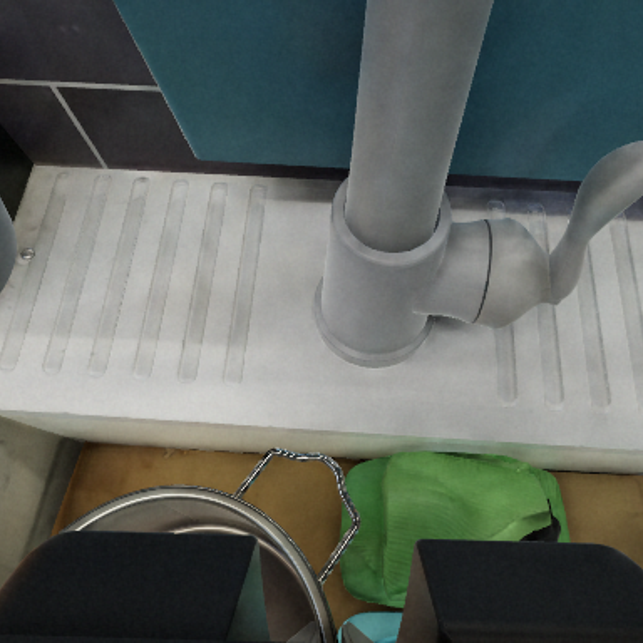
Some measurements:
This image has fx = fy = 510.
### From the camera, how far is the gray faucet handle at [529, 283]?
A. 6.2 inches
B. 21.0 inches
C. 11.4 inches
A

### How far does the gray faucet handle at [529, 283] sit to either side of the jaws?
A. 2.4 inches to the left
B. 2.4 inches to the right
B

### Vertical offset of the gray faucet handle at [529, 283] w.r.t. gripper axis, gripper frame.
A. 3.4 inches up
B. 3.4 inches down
A

